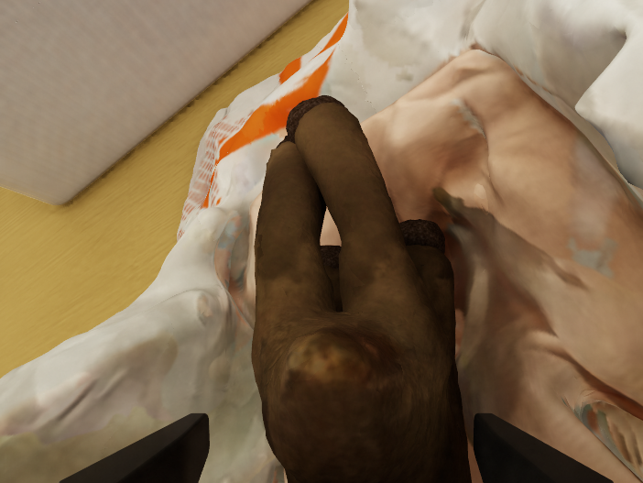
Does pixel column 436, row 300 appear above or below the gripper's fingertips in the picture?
Pixel column 436, row 300 appears above the gripper's fingertips in the picture.
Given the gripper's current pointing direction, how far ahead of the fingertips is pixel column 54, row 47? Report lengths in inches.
Around 6.1 in to go.
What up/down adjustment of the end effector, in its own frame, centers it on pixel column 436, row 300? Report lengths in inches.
Move 0.9 in up.
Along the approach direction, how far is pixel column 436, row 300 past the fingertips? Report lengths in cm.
Estimated 4.4 cm.
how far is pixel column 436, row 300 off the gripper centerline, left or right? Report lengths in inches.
Approximately 1.3 in right.
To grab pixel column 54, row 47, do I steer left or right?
Should be left.
